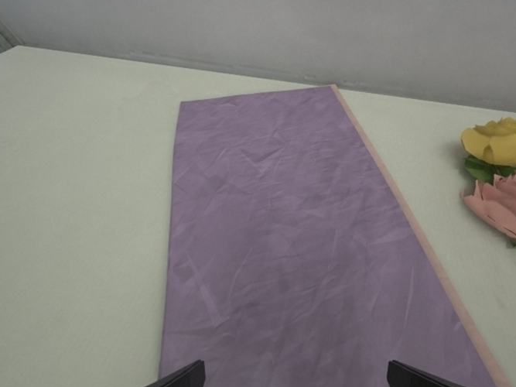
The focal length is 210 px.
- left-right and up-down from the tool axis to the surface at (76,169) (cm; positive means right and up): [-25.1, 6.3]
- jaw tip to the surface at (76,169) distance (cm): 30.9
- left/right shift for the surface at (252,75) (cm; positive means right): -5.8
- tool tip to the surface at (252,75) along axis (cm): 35.1
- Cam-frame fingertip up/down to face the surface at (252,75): up
